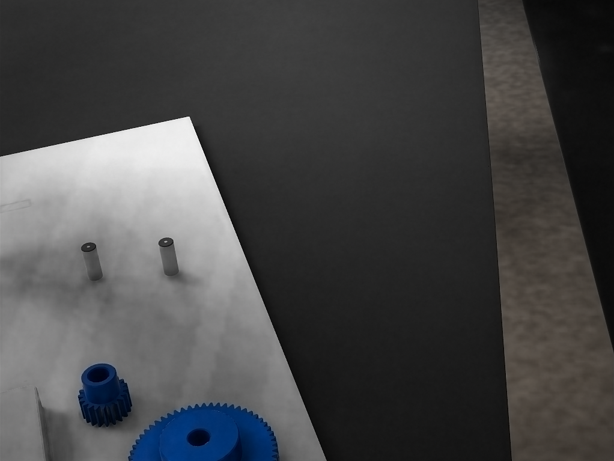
depth of the small blue gear at (107, 389): 0.53m
extra camera distance point (569, 74) compared to point (510, 405): 0.67m
point (578, 190) z distance from camera: 1.98m
viewer distance to point (72, 395): 0.56m
